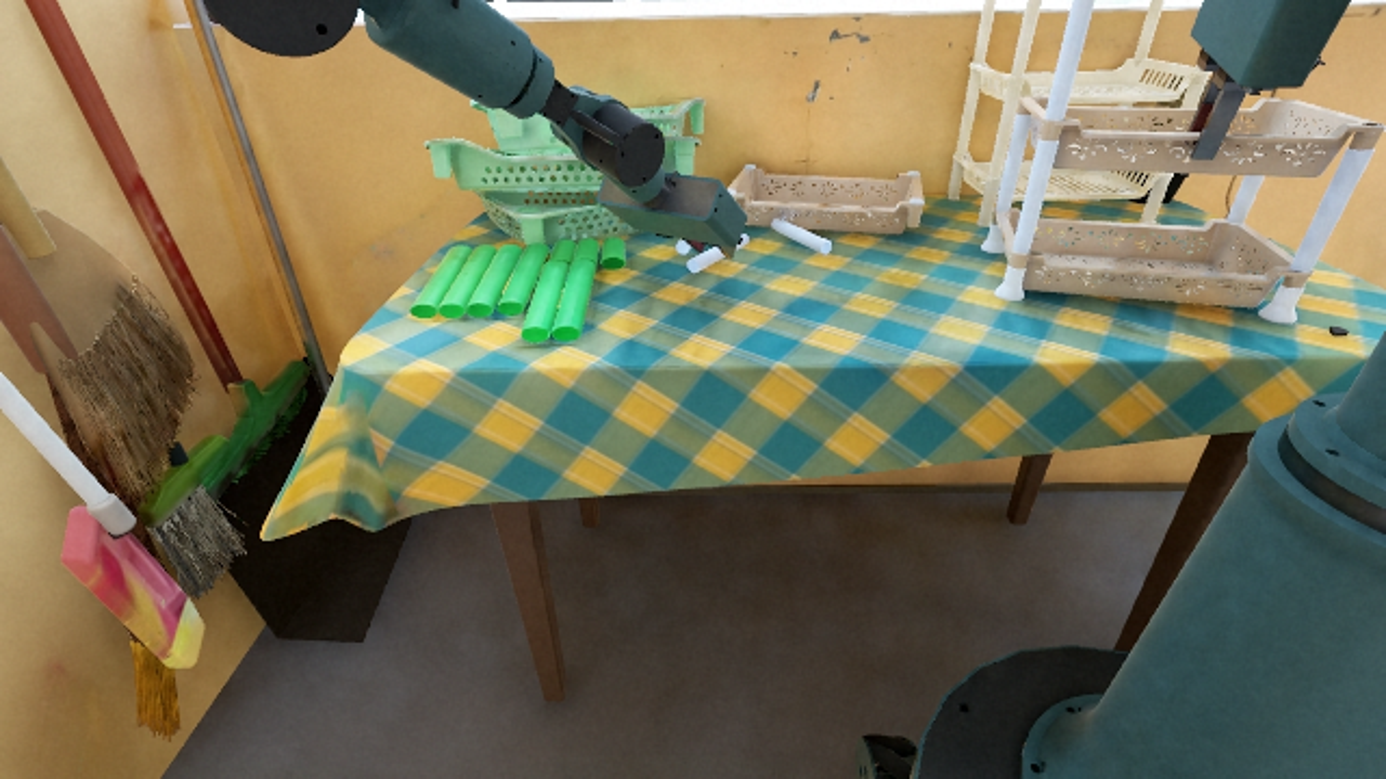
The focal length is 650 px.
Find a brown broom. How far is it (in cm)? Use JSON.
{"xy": [83, 275], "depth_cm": 76.6}
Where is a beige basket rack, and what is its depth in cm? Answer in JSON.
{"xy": [1270, 148], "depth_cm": 59.7}
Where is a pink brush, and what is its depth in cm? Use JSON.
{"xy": [96, 557], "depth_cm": 69.6}
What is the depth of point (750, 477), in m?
0.668
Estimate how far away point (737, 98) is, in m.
0.999
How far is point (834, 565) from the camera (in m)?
1.234
